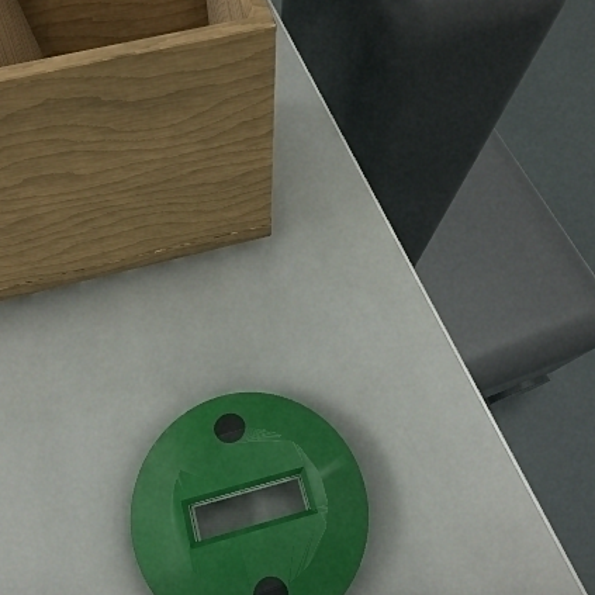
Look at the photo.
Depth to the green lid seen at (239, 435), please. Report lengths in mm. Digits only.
143
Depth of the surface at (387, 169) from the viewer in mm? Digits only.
419
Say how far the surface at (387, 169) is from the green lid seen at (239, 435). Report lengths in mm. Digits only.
321
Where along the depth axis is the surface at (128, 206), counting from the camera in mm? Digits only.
149
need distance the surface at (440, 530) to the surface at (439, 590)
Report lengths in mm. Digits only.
16
